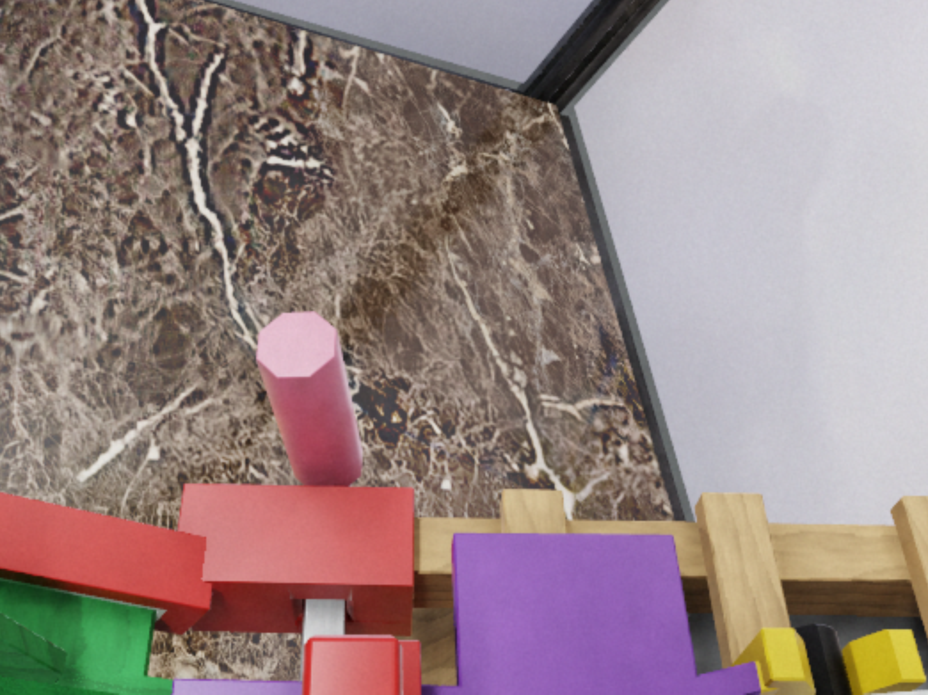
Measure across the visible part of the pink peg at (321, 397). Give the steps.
Real span ≈ 1.3 cm
Opposite edges: (272, 409), (349, 392)
Apparent span = √((349 - 272)² + (409 - 392)²) = 79 px
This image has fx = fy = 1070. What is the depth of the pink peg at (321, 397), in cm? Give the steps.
Distance = focal length × real span / apparent span = 1070 × 1.3 / 79 = 17.6 cm
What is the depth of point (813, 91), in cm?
69.0
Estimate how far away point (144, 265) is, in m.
0.603
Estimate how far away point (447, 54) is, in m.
0.881
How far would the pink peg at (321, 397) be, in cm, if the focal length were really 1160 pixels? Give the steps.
Distance = focal length × real span / apparent span = 1160 × 1.3 / 79 = 19.1 cm
